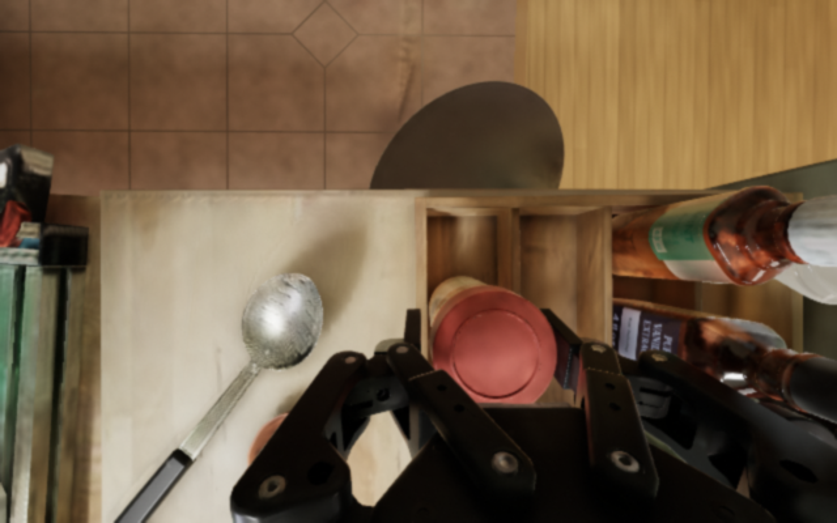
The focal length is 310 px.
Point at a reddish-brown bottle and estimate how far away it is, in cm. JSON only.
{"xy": [759, 217], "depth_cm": 14.1}
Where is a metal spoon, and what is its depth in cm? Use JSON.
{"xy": [285, 298], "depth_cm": 23.6}
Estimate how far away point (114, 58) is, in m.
1.17
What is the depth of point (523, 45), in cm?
117.2
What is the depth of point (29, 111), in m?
1.17
